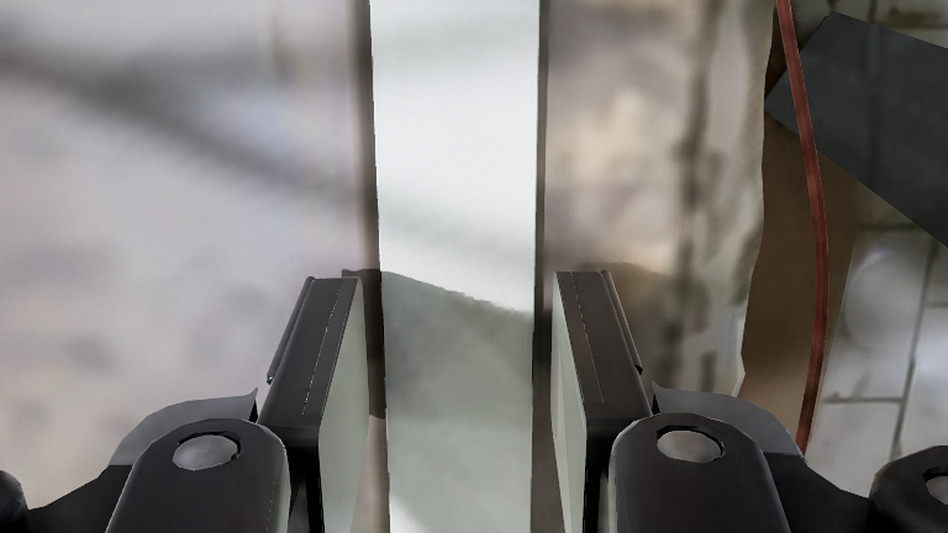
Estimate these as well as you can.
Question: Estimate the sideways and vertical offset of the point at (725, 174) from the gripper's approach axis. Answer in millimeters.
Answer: 34 millimeters right, 20 millimeters up

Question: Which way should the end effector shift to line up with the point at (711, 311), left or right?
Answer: right

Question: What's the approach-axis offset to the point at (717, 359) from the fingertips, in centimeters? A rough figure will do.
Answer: roughly 1 centimeter

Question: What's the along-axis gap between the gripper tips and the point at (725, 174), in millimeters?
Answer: roughly 9 millimeters

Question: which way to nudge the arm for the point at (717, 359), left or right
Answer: right

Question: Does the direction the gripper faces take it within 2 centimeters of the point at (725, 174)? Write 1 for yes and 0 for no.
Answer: 0

